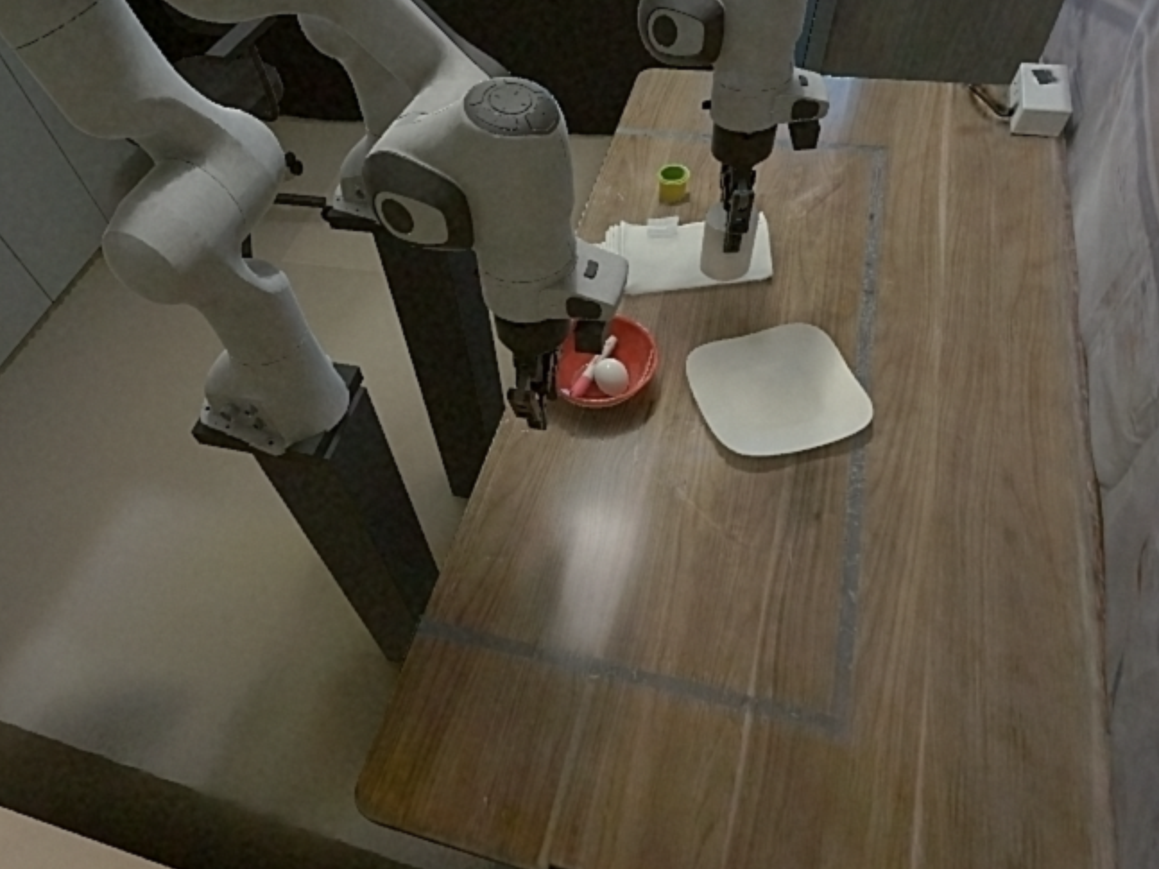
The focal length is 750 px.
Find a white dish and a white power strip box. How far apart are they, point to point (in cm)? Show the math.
White dish: at (758, 404), depth ≈ 102.6 cm
White power strip box: at (1034, 94), depth ≈ 123.6 cm
Offset across the image ≈ 76.1 cm
Depth offset = 123.6 - 102.6 = 21.0 cm
Straight-line distance = √(offset across the image² + depth offset²) = √(76.1² + 21.0²) = 78.9 cm
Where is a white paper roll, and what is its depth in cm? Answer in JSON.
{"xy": [713, 264], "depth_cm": 104.5}
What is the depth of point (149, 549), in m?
2.109
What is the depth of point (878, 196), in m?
1.222
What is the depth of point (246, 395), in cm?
101.2
